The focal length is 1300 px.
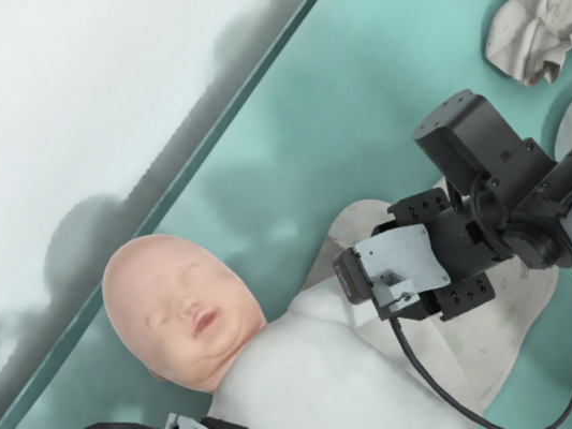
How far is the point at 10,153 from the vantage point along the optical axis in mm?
1010

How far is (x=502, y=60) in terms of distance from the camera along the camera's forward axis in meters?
1.212

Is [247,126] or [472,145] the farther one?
[247,126]

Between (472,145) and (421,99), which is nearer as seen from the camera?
(472,145)

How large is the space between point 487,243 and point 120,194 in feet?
1.352

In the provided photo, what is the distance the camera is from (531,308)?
1.137 m

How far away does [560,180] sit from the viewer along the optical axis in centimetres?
90.1

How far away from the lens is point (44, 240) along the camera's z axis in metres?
1.152

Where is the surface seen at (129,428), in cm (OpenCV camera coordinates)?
(-11.9, 16.2, 98.2)

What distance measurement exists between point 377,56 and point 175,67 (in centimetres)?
19.3

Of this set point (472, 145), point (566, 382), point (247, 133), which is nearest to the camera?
point (472, 145)

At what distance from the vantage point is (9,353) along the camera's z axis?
121.3cm

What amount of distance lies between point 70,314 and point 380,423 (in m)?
0.418

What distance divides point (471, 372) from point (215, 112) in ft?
1.371

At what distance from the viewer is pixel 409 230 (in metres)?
1.007

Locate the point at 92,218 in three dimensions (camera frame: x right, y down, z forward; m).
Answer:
(-0.182, 0.004, 1.223)

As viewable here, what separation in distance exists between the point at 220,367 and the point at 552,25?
45.2 cm

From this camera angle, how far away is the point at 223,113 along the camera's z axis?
1252 millimetres

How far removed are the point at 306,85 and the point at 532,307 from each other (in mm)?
299

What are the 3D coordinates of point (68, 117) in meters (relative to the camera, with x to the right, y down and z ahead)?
(-0.179, -0.080, 1.066)

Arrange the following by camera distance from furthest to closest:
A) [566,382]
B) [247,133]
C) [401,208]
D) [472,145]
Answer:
1. [247,133]
2. [566,382]
3. [401,208]
4. [472,145]

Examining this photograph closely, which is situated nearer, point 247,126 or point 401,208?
point 401,208

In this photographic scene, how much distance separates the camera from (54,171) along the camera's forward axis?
109.5 cm
